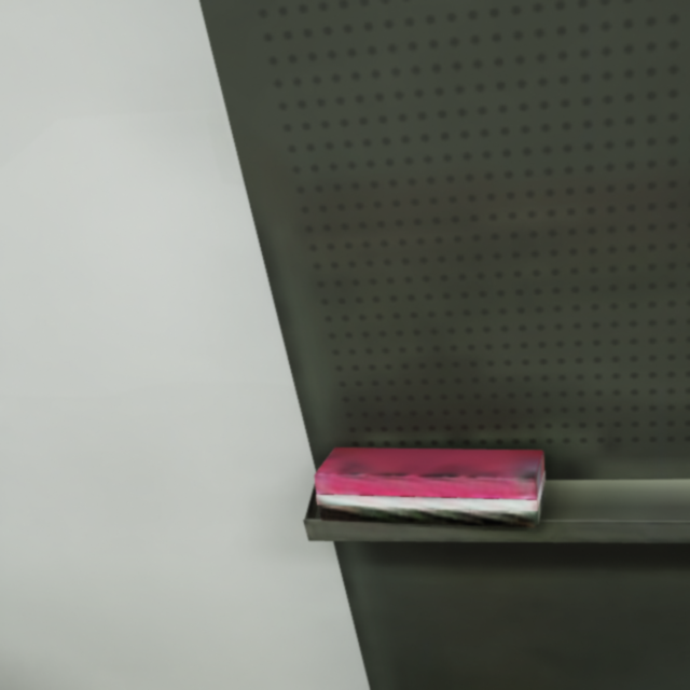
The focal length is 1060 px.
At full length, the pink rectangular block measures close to 13.5 centimeters.
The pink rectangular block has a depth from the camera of 62.3 centimeters.
